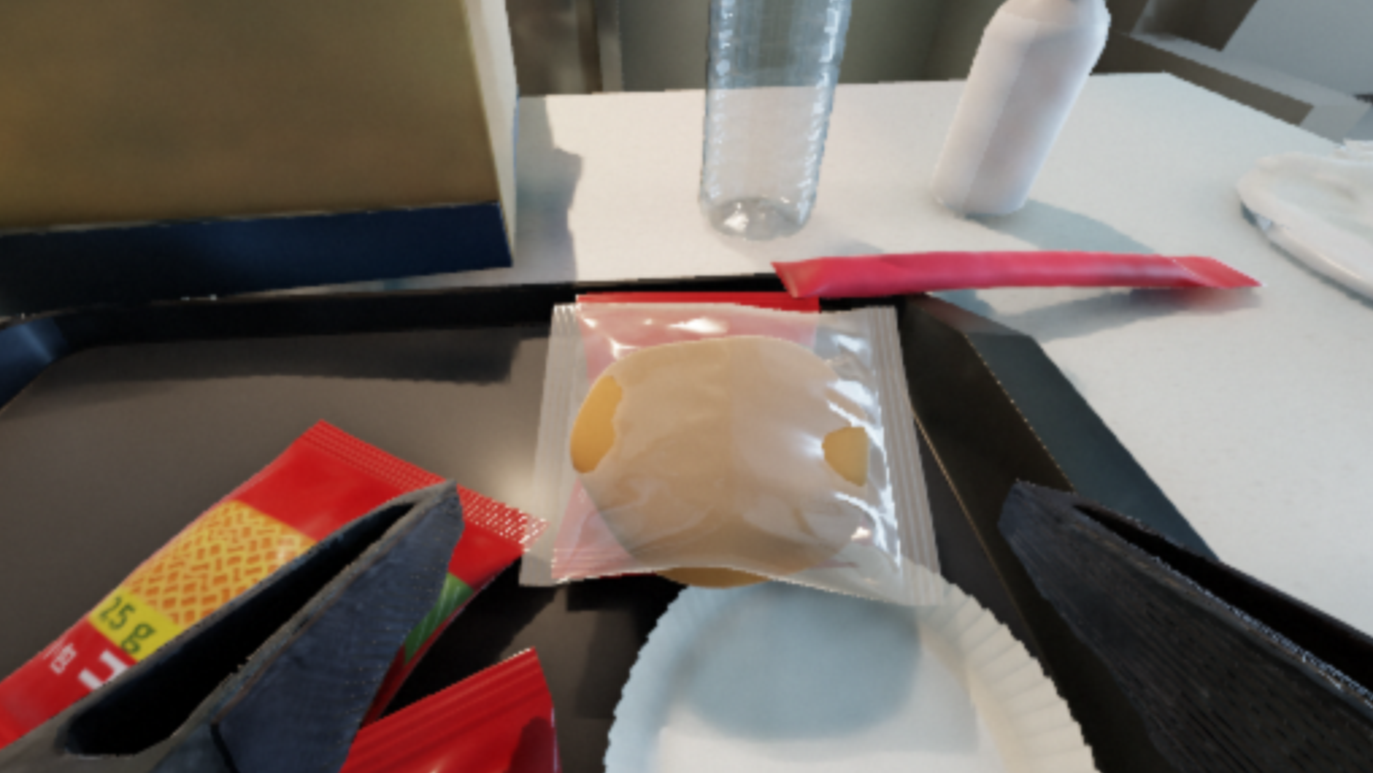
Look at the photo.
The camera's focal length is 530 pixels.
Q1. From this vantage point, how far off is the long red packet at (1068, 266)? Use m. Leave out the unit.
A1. 0.235

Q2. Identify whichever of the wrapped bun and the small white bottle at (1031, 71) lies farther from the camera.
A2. small white bottle

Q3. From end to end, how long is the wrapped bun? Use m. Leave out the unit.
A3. 0.098

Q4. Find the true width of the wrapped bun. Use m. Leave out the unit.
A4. 0.067

